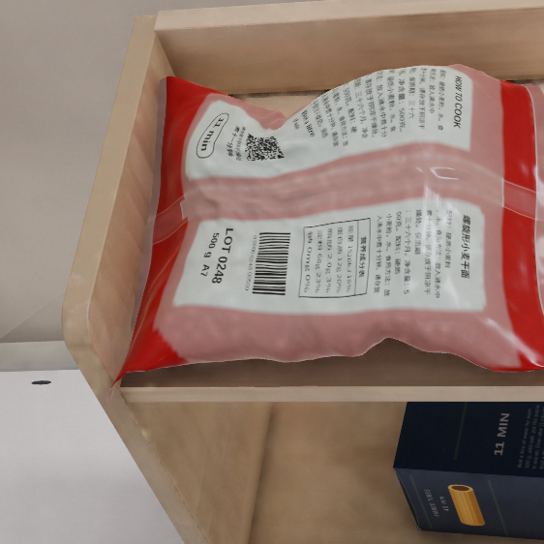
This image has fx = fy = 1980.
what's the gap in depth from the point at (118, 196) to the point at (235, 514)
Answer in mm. 163
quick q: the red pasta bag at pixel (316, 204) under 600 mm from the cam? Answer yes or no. No.
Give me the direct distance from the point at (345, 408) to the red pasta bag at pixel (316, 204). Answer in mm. 285
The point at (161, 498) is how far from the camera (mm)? 1050
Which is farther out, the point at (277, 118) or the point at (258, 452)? point at (258, 452)
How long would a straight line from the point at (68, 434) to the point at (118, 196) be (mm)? 554
